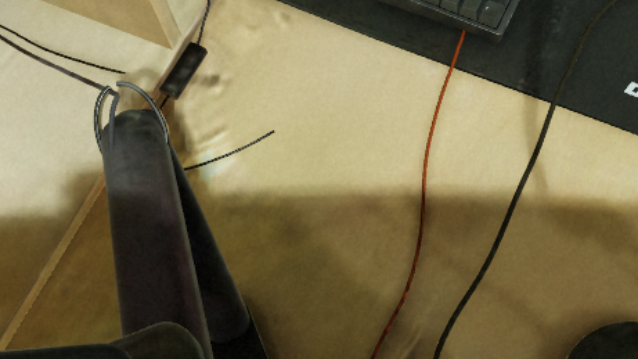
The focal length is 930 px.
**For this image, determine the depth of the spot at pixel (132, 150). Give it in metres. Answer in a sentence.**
The camera is 0.550 m from the spot at pixel (132, 150).

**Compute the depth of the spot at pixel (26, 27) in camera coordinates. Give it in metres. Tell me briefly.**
Estimated at 0.926 m.

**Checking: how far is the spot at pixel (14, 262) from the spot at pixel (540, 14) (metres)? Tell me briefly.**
Around 0.540 m, point to point.

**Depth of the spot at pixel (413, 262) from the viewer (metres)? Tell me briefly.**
About 0.806 m from the camera.

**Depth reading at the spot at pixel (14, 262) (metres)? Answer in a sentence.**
I'd estimate 0.822 m.

